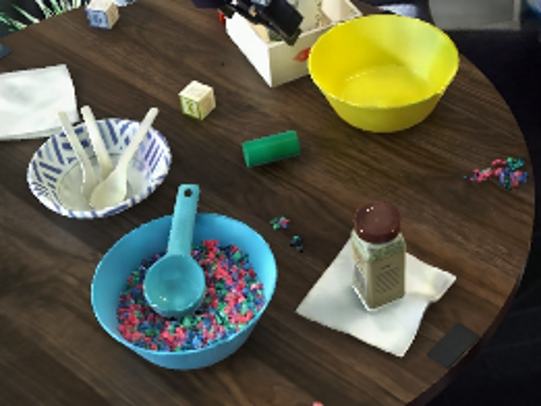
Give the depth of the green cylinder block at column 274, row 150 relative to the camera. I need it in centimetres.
About 127 centimeters.
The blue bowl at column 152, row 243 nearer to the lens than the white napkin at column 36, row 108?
Yes.
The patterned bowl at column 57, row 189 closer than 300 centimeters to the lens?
Yes.
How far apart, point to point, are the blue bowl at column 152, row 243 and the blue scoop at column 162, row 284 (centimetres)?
About 5 centimeters.
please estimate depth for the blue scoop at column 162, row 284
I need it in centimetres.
About 113 centimeters.
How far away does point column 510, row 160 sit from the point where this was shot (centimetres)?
About 125 centimeters.
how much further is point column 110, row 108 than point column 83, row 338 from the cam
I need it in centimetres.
About 25 centimeters.
